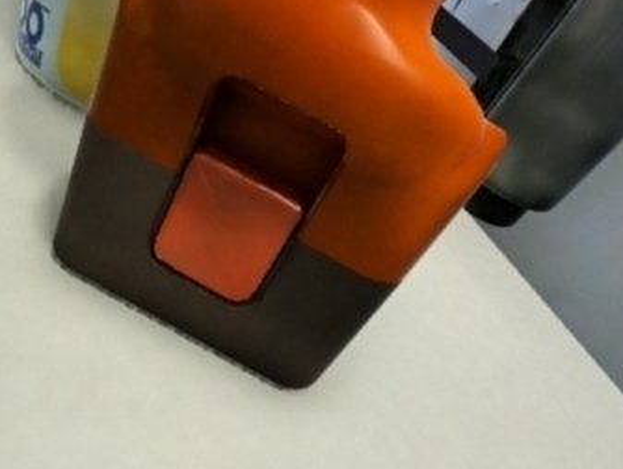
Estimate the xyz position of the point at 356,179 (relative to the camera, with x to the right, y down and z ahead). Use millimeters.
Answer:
(7, -10, 85)

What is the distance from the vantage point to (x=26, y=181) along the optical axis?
0.393 feet

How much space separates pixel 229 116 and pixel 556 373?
158 mm

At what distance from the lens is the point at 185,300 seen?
0.335 feet

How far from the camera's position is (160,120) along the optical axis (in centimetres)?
8.4

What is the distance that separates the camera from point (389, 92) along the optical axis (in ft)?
0.247

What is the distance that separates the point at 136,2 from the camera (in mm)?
78

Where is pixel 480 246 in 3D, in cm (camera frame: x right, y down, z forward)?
(8.0, 0.6, 25.1)

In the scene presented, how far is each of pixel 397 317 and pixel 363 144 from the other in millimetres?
94

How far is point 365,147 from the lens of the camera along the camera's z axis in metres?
0.079

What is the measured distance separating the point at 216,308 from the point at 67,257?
37 mm

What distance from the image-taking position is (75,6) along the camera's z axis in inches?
5.74

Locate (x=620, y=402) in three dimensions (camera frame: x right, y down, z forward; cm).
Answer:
(10.8, 6.0, 19.2)

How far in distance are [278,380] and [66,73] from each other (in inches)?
5.11

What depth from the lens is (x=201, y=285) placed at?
3.99 inches

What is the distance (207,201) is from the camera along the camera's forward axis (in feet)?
0.295

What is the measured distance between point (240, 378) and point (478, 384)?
82 millimetres
